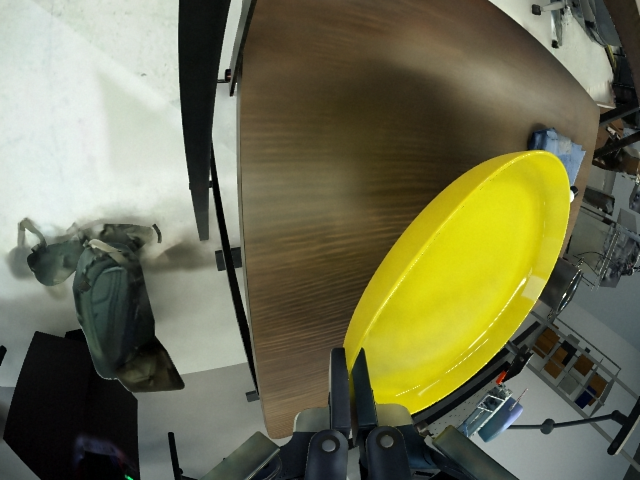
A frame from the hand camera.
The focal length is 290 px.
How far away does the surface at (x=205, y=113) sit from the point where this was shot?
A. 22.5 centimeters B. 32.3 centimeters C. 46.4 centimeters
A
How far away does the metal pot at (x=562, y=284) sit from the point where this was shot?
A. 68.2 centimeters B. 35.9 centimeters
B
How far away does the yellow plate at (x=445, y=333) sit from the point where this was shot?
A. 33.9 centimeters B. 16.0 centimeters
B
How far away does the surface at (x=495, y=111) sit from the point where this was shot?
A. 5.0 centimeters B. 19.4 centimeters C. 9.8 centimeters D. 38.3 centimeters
B
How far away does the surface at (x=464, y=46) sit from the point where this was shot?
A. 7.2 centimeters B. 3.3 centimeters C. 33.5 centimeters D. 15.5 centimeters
D
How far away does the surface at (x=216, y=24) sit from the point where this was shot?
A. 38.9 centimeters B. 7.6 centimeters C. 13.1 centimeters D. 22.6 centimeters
C
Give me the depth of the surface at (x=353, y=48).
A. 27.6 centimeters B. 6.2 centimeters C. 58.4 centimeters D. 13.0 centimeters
D
